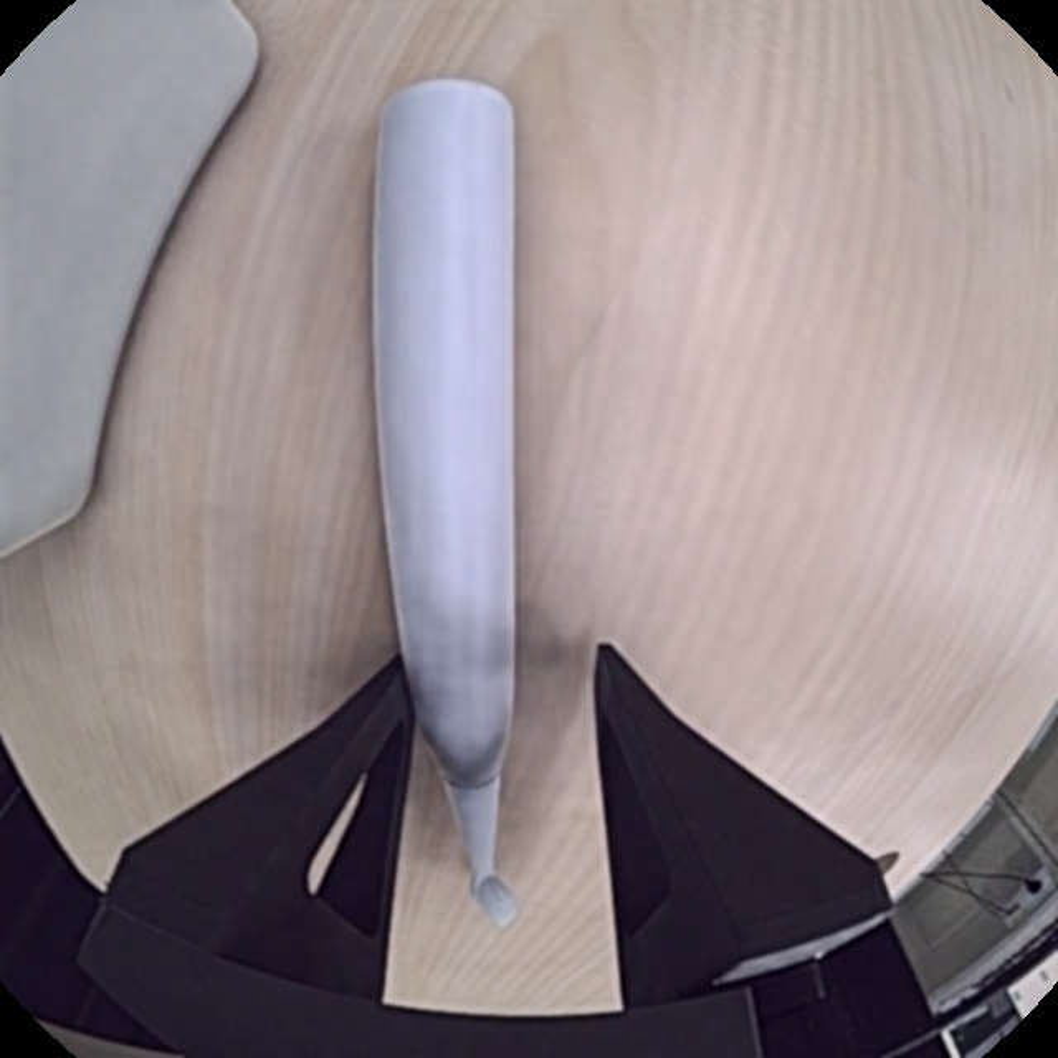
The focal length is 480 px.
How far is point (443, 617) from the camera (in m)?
0.083
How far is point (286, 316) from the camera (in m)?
0.088
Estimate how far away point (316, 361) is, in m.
0.091
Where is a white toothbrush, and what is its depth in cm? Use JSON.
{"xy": [443, 139], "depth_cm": 5.7}
